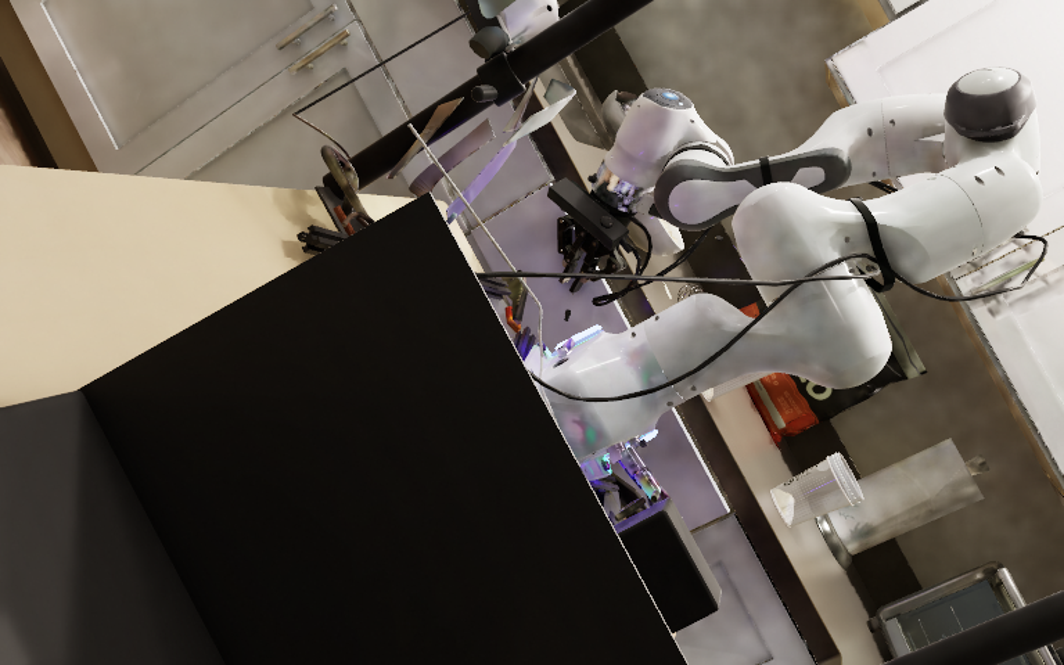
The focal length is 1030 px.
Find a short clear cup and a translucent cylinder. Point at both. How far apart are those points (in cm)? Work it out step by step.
Short clear cup: pixel (831, 486), depth ≈ 172.6 cm
Translucent cylinder: pixel (951, 481), depth ≈ 198.6 cm
Difference across the image ≈ 30.5 cm
Depth difference = 198.6 - 172.6 = 26.0 cm
Total distance = sqrt(difference across the image^2 + depth difference^2) = sqrt(30.5^2 + 26.0^2) = 40.1 cm
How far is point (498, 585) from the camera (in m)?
0.59
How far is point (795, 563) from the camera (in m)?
1.68
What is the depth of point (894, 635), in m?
1.95
